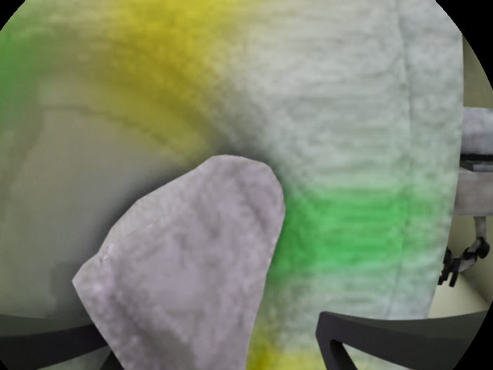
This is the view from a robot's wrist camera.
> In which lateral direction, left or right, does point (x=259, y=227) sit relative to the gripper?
right
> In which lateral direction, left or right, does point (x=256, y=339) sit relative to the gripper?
right
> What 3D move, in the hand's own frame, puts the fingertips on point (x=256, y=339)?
right 26 mm, then down 78 mm, then forward 82 mm
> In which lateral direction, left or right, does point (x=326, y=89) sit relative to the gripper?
right
